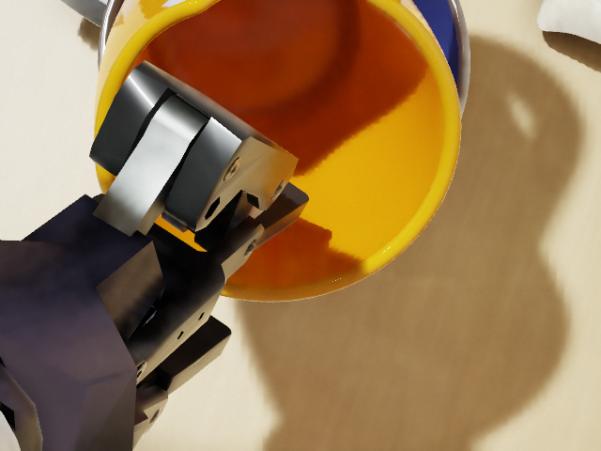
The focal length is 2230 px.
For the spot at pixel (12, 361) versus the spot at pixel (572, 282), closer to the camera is the spot at pixel (12, 361).
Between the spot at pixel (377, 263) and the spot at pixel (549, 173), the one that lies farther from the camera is the spot at pixel (549, 173).
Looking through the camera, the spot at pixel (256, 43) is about 600 millimeters away.
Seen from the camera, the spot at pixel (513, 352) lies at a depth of 661 millimeters.
